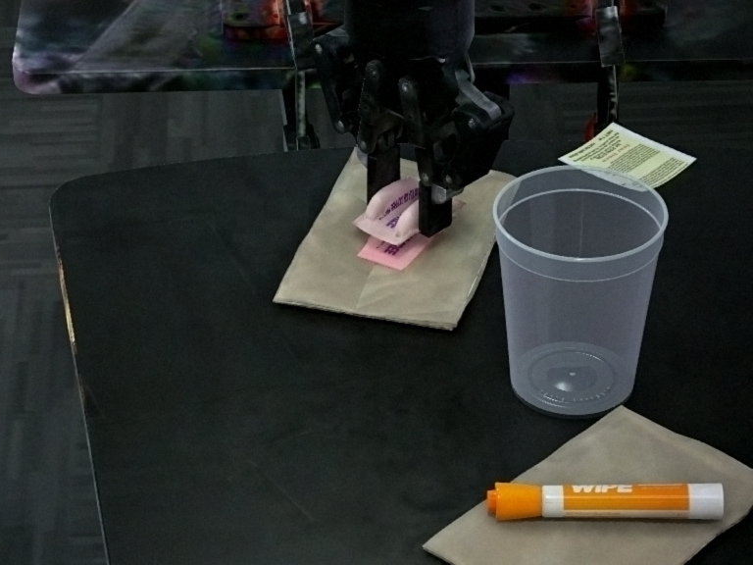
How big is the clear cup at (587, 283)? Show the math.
Physical span ≈ 13.6 cm
Opposite edges: (575, 164), (601, 415)
Apparent span = √((601 − 575)² + (415 − 164)²) = 252 px
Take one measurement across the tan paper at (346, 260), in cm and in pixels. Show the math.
Physical span ≈ 4.4 cm
Opposite edges: (302, 242), (371, 270)
Apparent span = √((371 − 302)² + (270 − 242)²) = 74 px
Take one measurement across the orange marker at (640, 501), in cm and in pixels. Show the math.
Physical span ≈ 9.2 cm
Opposite edges: (542, 501), (723, 501)
Apparent span = 723 − 542 = 181 px
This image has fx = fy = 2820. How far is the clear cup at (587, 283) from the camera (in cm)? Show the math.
Distance = focal length × physical span / apparent span = 2820 × 13.6 / 252 = 152.2 cm
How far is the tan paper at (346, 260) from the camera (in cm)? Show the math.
Distance = focal length × physical span / apparent span = 2820 × 4.4 / 74 = 167.7 cm
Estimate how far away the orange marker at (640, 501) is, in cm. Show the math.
Distance = focal length × physical span / apparent span = 2820 × 9.2 / 181 = 143.3 cm
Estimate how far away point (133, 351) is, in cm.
158.6
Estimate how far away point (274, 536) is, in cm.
145.0
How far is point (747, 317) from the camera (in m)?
1.599
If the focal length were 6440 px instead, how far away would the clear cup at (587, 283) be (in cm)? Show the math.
Distance = focal length × physical span / apparent span = 6440 × 13.6 / 252 = 347.6 cm
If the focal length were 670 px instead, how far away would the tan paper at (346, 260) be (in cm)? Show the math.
Distance = focal length × physical span / apparent span = 670 × 4.4 / 74 = 39.8 cm
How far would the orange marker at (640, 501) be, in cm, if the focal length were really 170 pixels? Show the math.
Distance = focal length × physical span / apparent span = 170 × 9.2 / 181 = 8.6 cm
